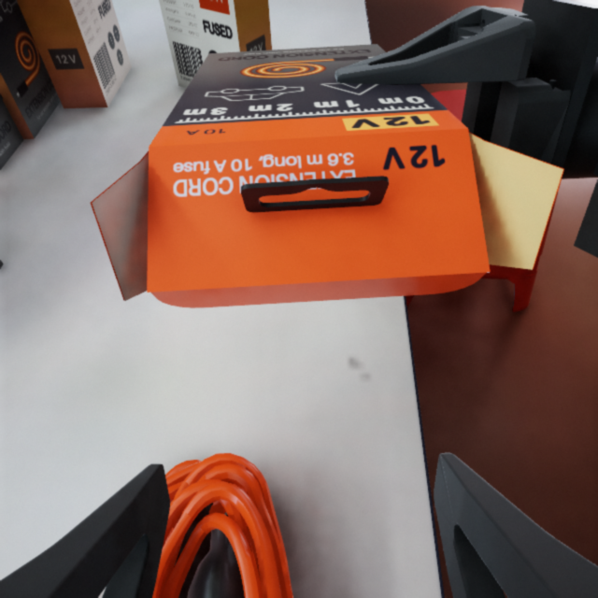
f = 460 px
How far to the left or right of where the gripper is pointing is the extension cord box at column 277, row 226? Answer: Left: 0.8 cm.
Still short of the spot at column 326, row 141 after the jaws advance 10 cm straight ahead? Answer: No.
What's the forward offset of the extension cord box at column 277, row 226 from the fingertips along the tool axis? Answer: 5.8 cm.
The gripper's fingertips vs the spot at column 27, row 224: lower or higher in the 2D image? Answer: Lower.
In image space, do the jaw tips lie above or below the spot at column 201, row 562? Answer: Above.
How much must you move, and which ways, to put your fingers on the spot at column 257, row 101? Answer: Left: 1.9 cm, up: 7.8 cm, forward: 12.4 cm.
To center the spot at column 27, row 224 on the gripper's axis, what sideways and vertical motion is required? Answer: Left: 23.1 cm, down: 2.3 cm.
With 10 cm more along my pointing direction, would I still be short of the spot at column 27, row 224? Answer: Yes.
